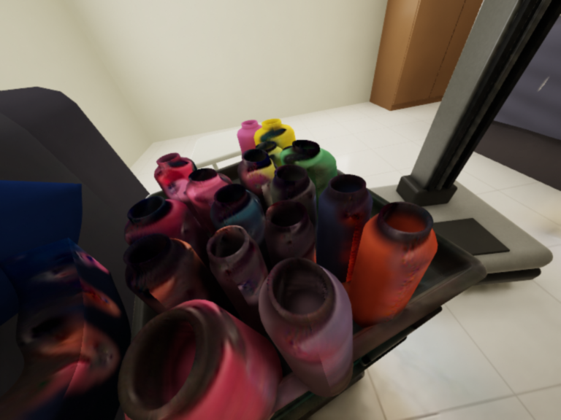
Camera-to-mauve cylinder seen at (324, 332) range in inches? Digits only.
2.6
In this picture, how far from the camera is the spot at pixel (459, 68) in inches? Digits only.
20.6
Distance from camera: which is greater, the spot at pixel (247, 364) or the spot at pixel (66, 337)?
spot at pixel (66, 337)
